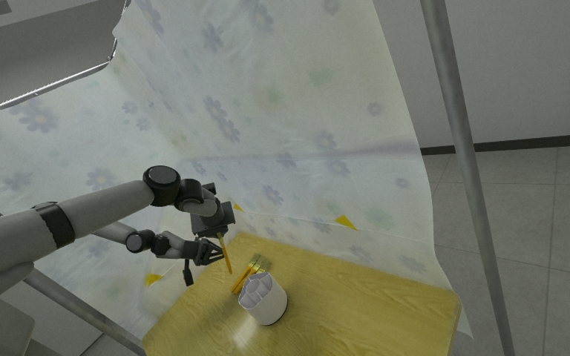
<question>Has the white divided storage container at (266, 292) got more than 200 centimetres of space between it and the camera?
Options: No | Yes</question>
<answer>No</answer>
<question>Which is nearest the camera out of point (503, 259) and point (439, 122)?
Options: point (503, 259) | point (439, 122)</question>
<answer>point (503, 259)</answer>
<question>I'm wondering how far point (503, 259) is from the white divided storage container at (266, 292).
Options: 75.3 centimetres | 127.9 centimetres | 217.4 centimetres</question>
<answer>127.9 centimetres</answer>
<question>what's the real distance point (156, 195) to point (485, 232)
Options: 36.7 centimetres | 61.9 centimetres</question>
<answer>61.9 centimetres</answer>
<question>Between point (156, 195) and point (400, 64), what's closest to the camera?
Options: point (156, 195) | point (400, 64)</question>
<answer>point (156, 195)</answer>
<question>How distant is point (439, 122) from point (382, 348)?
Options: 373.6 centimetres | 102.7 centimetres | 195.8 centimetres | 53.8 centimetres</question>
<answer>195.8 centimetres</answer>
